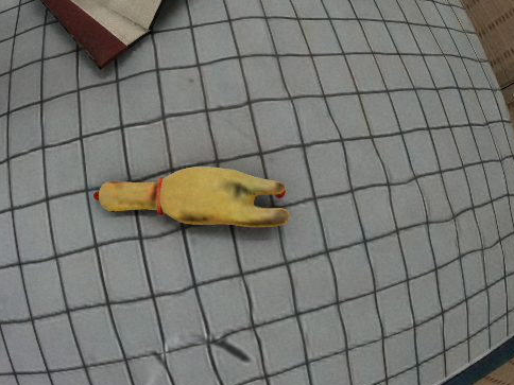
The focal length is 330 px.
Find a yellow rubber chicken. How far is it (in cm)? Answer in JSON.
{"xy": [208, 188], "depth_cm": 21.9}
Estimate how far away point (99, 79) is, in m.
0.254
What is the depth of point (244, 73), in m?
0.270
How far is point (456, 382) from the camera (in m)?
0.282
